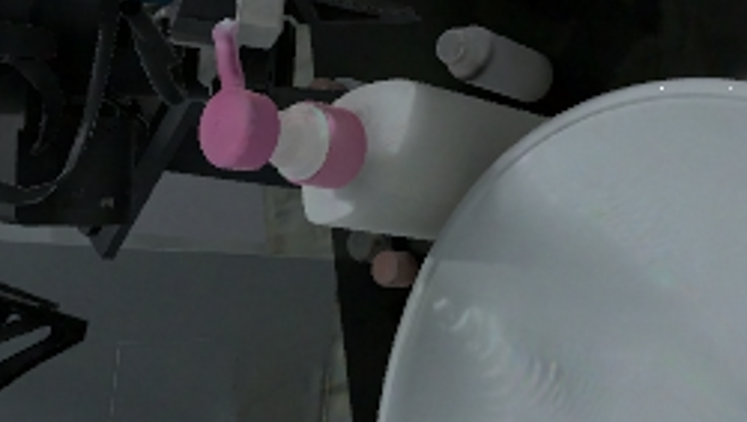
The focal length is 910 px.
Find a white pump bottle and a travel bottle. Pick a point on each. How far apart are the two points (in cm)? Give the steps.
White pump bottle: at (431, 148), depth ~ 40.7 cm
Travel bottle: at (518, 79), depth ~ 54.3 cm
Difference across the image ~ 6.0 cm
Depth difference = 54.3 - 40.7 = 13.6 cm
Total distance = sqrt(difference across the image**2 + depth difference**2) = sqrt(6.0**2 + 13.6**2) = 14.9 cm
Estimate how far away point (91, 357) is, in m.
1.268
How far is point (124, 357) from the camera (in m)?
1.308
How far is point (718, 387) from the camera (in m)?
0.459
